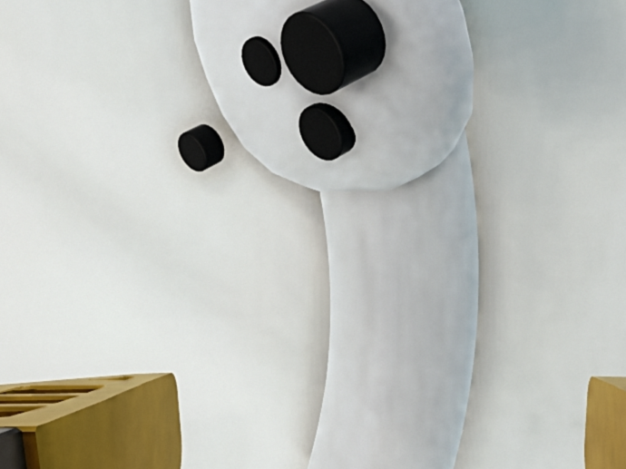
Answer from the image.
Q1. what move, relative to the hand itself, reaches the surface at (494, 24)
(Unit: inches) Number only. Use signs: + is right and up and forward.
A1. 0.8, 2.0, 2.8

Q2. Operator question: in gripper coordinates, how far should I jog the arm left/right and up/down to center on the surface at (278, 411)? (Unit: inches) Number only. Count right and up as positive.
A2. -0.9, -1.3

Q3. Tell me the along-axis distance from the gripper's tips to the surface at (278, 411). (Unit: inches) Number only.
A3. 2.8

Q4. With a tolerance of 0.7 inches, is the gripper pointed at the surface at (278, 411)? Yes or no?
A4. no

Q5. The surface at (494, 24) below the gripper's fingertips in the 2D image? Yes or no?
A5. no

